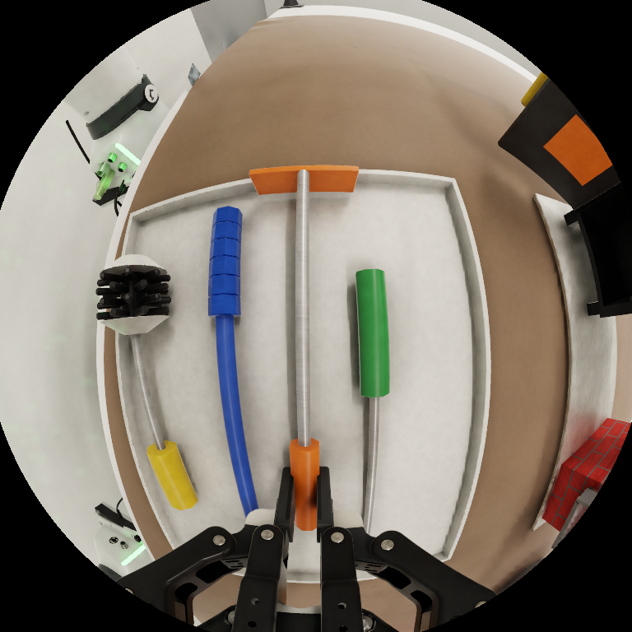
Q1. How far laterally do the gripper fingers have to travel to be aligned with the long blue rod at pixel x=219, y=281 (cm)? Digits only. Use signs: + is right.
A1. -4.2

Q2. Starting from the current fingertip position, how should the arm move in the gripper frame to reach the hook (cm)? Digits only. Positive means right and up and forward.
A2. [+3.4, +5.3, +0.8]

Q3. How much does the wrist need to advance for the fingertips to be even with the long blue rod (cm)? Digits only.
A3. 2.4

